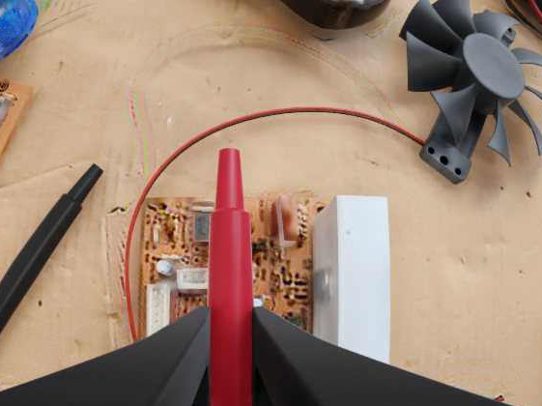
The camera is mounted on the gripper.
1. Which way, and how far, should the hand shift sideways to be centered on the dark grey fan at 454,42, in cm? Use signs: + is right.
+9.9
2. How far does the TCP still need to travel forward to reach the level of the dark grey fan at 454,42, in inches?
3.1
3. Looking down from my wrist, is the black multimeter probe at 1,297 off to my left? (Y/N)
Y
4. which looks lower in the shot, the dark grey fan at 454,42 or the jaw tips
the jaw tips
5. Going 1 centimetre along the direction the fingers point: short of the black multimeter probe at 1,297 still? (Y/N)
Y
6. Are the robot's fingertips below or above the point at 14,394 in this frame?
above
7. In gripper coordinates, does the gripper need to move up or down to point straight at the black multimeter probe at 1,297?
down
